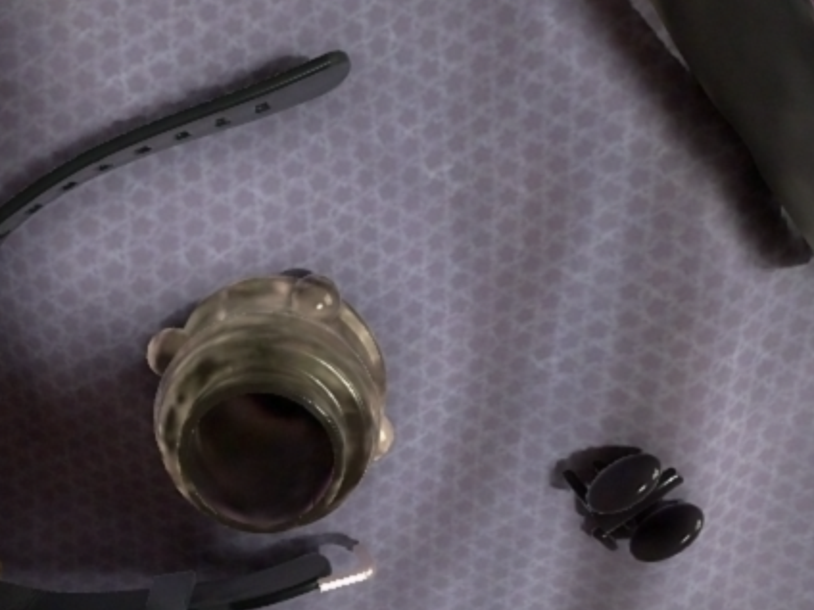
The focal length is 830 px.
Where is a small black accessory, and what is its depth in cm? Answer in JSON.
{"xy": [667, 539], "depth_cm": 15.5}
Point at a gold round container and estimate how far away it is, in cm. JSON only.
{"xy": [315, 392], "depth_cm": 13.6}
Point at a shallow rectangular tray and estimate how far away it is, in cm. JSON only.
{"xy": [718, 6], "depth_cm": 12.6}
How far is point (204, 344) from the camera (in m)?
0.14
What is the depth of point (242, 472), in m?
0.16
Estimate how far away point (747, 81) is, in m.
0.13
